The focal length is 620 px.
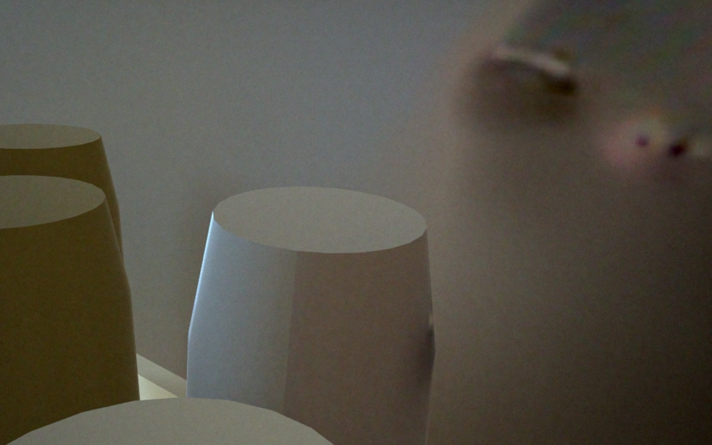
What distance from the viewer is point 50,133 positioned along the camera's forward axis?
306 mm

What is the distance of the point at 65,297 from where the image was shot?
19.2cm

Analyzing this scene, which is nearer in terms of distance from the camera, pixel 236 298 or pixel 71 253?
pixel 236 298

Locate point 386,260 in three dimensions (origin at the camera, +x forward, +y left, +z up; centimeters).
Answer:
(15.9, -0.8, -1.0)

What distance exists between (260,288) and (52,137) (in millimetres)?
196

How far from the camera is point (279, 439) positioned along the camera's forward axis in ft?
0.327

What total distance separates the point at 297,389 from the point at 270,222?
45 millimetres

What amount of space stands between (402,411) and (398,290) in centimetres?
3.5

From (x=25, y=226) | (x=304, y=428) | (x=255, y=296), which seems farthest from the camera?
(x=25, y=226)

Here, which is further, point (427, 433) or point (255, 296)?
point (427, 433)

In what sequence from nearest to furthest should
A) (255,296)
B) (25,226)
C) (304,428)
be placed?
(304,428)
(255,296)
(25,226)

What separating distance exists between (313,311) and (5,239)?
9.6 centimetres

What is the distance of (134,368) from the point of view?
23.1 centimetres

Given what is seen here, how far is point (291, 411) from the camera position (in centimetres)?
15.9

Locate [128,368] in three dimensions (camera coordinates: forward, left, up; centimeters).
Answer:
(22.4, 8.2, -5.2)

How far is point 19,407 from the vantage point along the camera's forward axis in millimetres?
190

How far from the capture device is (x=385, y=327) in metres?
0.162

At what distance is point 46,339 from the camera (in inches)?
7.45

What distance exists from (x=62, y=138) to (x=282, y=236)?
188mm

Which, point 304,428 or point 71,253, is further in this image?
point 71,253

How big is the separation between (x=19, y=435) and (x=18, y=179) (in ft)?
0.297

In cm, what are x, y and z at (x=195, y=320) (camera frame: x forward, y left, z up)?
(17.7, 4.6, -2.8)

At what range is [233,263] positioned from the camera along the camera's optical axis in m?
0.161
